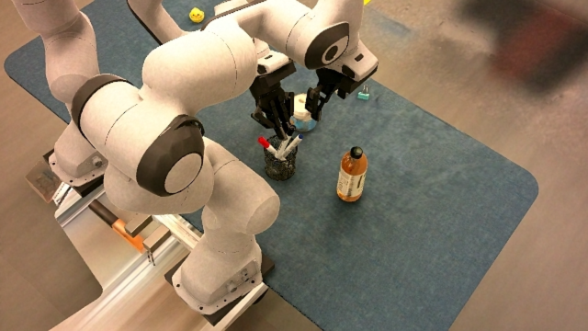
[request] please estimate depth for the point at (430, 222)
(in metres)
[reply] 1.52
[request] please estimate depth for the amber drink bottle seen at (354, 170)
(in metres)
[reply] 1.43
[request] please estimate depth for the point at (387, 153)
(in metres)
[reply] 1.64
